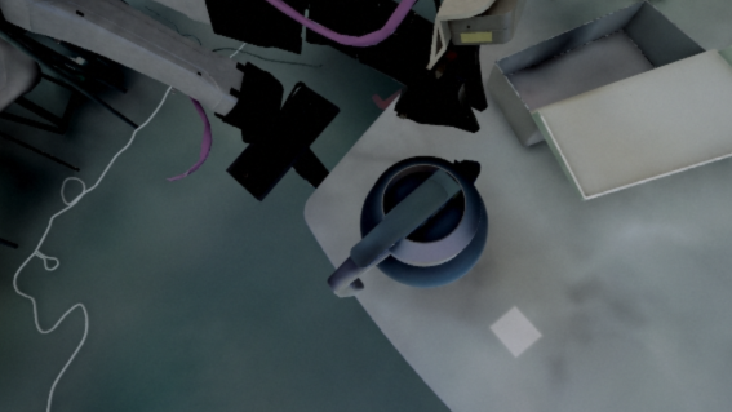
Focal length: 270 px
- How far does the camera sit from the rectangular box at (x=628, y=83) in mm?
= 376
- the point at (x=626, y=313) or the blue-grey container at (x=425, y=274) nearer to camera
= blue-grey container at (x=425, y=274)
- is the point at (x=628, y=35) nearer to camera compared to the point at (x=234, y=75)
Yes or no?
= no
